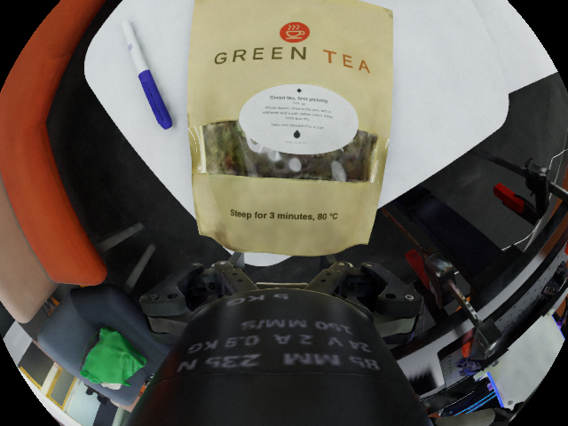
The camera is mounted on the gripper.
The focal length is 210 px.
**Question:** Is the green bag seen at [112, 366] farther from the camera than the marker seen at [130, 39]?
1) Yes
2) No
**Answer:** 1

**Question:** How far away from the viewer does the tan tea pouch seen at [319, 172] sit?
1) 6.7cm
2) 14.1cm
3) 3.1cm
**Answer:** 2

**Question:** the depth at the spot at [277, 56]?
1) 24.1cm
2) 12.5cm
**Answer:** 2

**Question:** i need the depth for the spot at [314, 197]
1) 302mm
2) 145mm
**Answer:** 2

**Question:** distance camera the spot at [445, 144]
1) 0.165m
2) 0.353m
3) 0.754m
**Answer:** 1

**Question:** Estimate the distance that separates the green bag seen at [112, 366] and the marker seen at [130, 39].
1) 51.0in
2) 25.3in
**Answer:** 1

